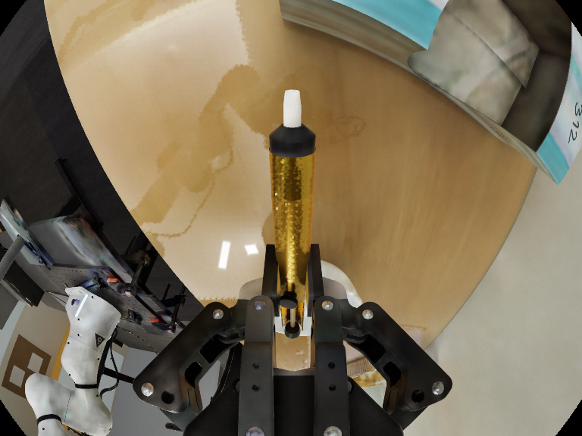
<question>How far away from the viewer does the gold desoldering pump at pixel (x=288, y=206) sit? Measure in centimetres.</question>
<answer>9.7 cm</answer>
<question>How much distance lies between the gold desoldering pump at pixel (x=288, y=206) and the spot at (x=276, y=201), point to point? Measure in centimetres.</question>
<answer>0.5 cm</answer>
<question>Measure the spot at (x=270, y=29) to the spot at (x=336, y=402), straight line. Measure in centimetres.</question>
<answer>21.3 cm</answer>
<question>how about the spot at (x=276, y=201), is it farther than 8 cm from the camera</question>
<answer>Yes</answer>
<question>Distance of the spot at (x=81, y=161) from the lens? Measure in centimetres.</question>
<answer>100.8 cm</answer>
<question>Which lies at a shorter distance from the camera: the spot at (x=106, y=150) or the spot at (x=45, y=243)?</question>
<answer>The spot at (x=106, y=150)</answer>
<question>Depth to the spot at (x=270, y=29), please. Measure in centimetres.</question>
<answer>13.2 cm</answer>
